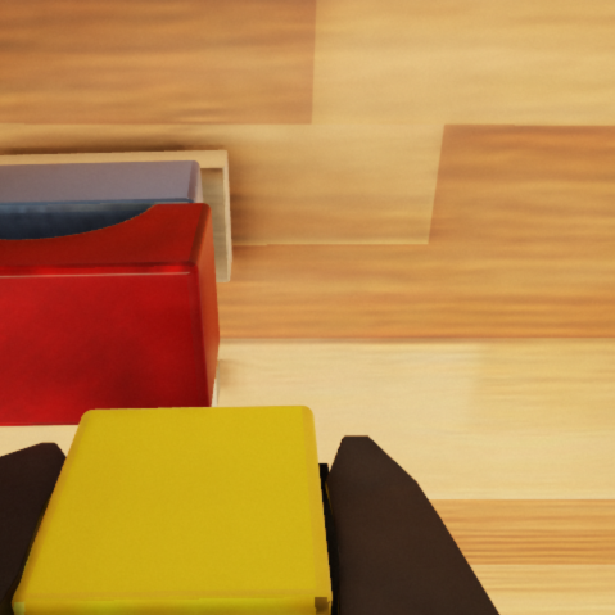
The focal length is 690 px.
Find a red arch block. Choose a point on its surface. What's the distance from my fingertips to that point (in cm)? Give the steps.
Where the fingertips would meet: at (199, 509), depth ≈ 8.9 cm
Red arch block: at (23, 358), depth ≈ 11.1 cm
Ahead = object depth - fingertip depth = 11.1 - 8.9 = 2.2 cm
Right of the fingertips ≈ -3.0 cm
Down from the fingertips ≈ -2.0 cm
Total distance = √(ahead² + right² + down²) = √(2.2² + (-3.0)² + (-2.0)²) = 4.2 cm
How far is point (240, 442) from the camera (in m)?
0.078
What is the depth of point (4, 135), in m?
0.165
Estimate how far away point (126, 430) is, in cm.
8.1
